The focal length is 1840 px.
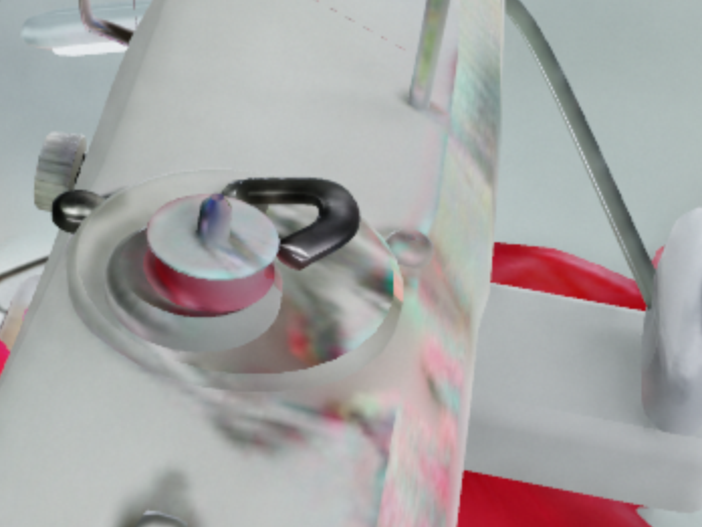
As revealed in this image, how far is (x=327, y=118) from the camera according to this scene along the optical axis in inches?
13.61

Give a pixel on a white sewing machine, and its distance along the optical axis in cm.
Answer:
(329, 265), 30.8 cm

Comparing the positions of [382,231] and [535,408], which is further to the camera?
[535,408]

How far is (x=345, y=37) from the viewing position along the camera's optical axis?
36.7cm

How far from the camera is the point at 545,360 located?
15.88 inches

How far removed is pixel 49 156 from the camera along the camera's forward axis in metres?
0.467

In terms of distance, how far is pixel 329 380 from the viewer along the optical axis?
0.289 meters

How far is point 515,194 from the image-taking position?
703 mm

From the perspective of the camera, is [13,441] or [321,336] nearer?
[13,441]

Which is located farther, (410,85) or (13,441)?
(410,85)

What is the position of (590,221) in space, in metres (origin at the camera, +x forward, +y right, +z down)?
(0.696, 0.088, -0.016)

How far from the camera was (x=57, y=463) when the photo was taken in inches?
10.52

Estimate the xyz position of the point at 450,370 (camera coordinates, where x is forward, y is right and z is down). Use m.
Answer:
(0.306, 0.016, 0.017)

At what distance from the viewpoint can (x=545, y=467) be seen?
396 mm

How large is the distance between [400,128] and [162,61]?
1.92 inches

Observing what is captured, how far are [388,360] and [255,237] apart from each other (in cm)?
2.9

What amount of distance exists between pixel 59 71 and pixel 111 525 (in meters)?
0.483
